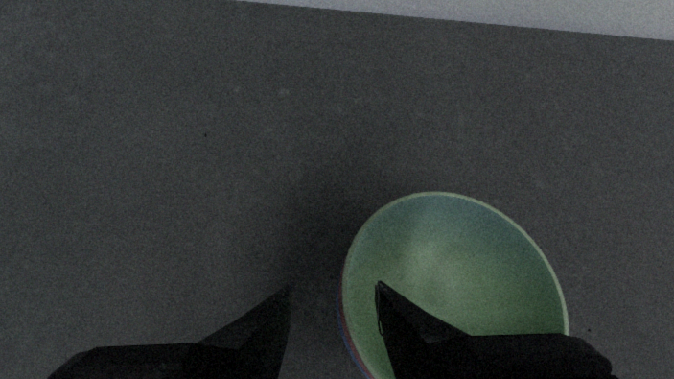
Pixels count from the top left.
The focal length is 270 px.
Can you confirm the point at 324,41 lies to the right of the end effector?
No
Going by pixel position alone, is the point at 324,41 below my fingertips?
No.
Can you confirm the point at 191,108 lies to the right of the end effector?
No
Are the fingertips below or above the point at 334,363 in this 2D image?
In the 2D image, the fingertips are above the point at 334,363.
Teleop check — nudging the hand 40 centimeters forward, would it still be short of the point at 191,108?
No
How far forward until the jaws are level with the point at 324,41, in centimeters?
38.0 centimeters or so.
